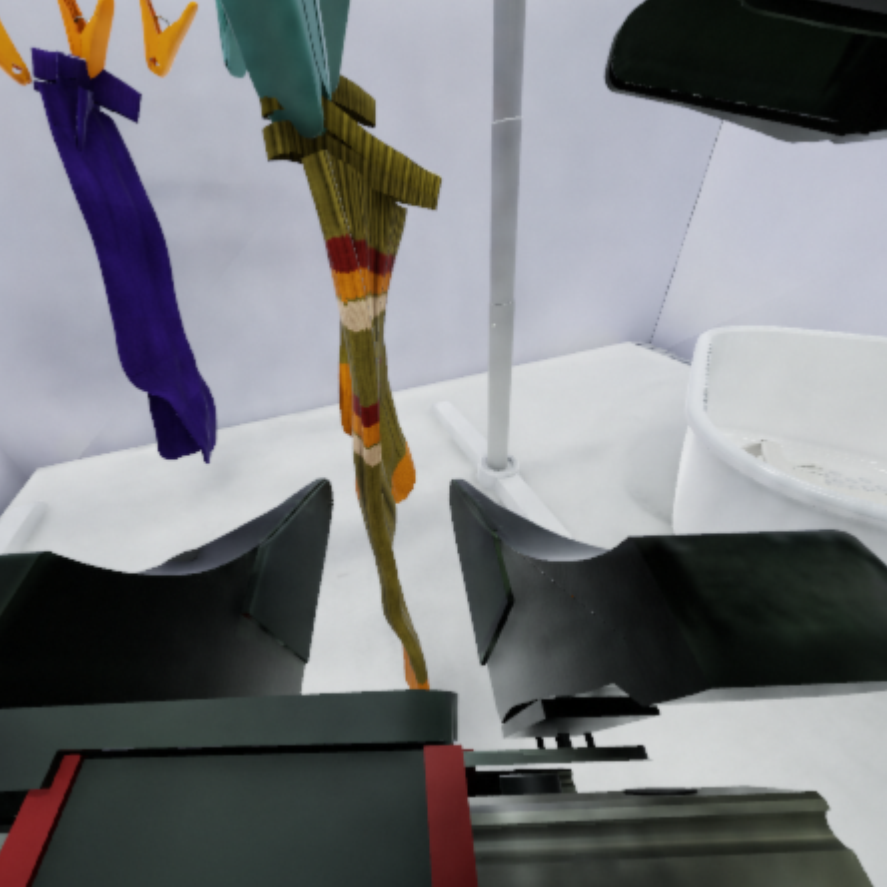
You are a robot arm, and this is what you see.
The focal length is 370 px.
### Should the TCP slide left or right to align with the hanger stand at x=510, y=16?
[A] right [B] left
[A]

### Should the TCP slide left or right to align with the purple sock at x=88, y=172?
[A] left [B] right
[A]

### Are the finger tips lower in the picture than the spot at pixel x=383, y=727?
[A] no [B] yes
[A]

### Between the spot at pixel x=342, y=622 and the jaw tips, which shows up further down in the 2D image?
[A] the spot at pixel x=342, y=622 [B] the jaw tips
[A]

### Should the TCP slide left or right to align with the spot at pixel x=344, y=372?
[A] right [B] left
[B]

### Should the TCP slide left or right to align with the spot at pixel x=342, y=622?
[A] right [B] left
[B]

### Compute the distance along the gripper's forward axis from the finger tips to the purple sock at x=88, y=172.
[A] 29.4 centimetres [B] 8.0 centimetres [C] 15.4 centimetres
[A]

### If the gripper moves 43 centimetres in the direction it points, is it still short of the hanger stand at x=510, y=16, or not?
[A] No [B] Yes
[A]

